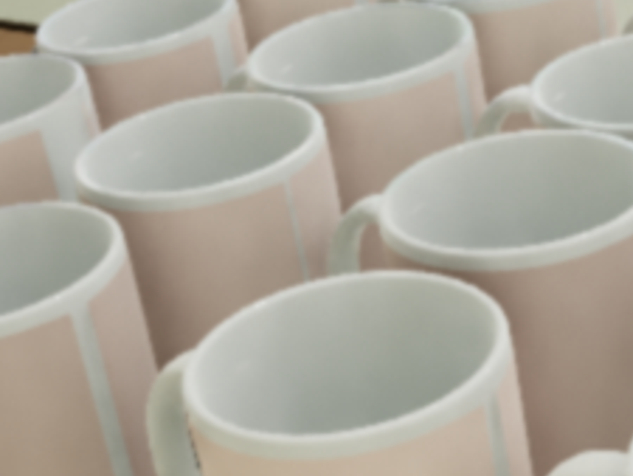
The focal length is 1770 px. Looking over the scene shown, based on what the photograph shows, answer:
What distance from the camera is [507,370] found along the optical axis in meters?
0.429

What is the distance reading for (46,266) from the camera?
572mm

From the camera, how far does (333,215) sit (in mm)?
584

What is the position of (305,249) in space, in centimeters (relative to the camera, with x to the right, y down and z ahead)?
(-0.4, 0.4, 56.9)

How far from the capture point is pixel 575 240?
1.558 feet

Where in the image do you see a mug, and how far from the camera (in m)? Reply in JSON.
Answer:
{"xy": [386, 460], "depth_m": 0.409}

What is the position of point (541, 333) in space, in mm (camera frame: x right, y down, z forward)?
(62, 26, 484)

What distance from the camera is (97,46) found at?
2.506 ft

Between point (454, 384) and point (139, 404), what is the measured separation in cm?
10.5

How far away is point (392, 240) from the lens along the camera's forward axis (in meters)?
0.500

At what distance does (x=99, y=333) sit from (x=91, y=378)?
0.045 ft

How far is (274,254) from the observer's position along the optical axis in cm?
56.3

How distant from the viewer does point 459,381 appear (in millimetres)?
478
